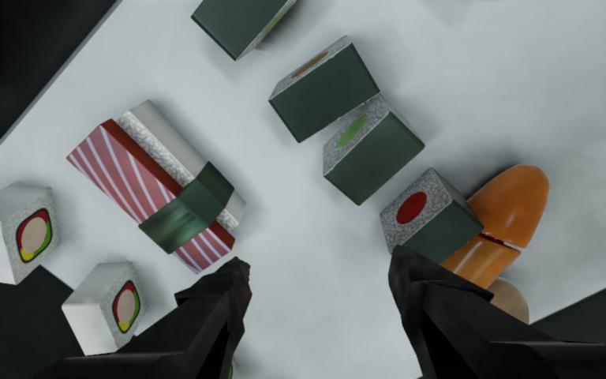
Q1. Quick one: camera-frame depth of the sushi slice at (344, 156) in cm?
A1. The depth is 15.0 centimetres.

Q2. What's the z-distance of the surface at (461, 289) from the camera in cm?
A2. It's 10.0 centimetres away.

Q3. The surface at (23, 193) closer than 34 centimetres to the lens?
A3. Yes

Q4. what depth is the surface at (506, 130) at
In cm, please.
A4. Looks like 17.9 centimetres.

